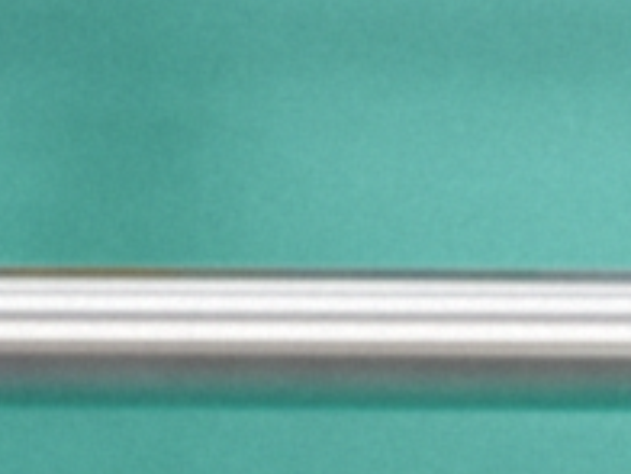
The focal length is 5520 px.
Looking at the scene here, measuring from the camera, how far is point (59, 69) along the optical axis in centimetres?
74.4

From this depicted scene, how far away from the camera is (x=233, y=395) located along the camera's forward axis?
603 mm

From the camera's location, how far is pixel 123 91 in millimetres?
742

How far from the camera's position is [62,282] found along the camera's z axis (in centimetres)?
60.2

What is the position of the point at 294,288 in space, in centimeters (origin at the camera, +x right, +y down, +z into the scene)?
(-0.2, 0.6, 60.3)

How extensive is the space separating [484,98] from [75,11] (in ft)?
0.188

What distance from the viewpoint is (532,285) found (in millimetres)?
605

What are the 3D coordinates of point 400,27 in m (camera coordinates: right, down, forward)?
(0.012, -0.029, 0.753)

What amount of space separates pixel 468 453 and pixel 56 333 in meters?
0.111

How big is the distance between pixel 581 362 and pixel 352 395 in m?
0.025

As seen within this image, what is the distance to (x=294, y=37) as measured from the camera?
0.751 metres

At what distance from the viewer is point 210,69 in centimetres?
74.6

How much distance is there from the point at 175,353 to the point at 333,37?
157mm

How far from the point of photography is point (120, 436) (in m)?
0.698

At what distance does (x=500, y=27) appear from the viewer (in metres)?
0.754

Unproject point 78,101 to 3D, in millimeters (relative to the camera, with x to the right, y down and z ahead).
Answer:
(-32, -18, 740)
